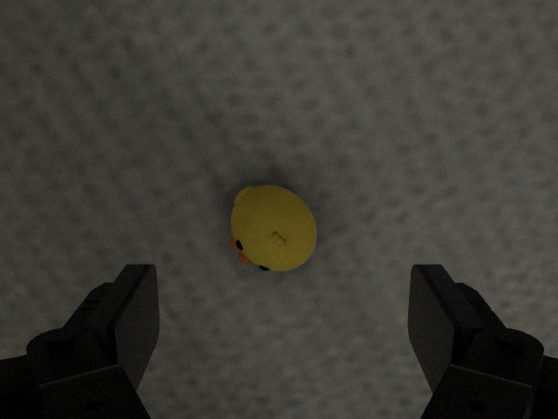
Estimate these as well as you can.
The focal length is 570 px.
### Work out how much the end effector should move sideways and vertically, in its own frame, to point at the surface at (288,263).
0.002 metres to the right and 0.011 metres down

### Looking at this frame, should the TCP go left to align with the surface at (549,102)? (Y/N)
N

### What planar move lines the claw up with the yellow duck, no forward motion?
0.001 metres to the right and 0.002 metres up

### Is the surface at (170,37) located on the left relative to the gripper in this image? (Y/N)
Y

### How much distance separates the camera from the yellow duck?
0.198 metres

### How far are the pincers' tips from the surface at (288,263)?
0.052 metres

